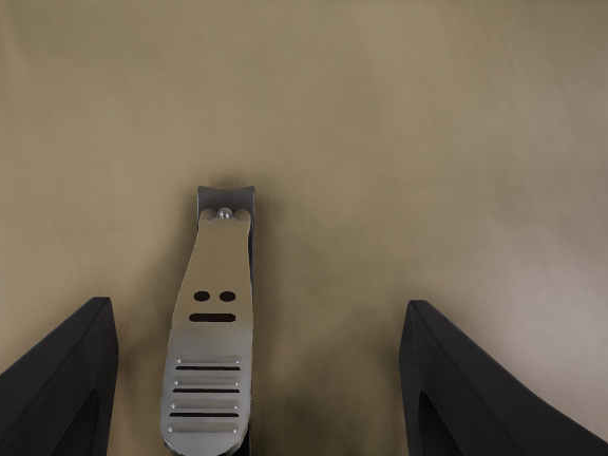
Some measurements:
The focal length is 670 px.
I'm wondering how far the silver nail clipper seen at (222, 387) is from the spot at (493, 399). Round it.

Straight line: 3 centimetres.

Which of the spot at (350, 50) and the silver nail clipper seen at (222, 387) is at the front, depth-wise?

That would be the silver nail clipper seen at (222, 387).

Between the spot at (140, 101) and the spot at (438, 15), what's the distance? Round it.

approx 6 centimetres

the spot at (588, 369) further than 5.1 centimetres from cam
(Y/N)

Y.

More than 20 centimetres between the camera and the spot at (493, 399)? (Y/N)

N.

Checking: how far is the spot at (77, 233) from my camera right now? Round it.

I'd say 12 centimetres.

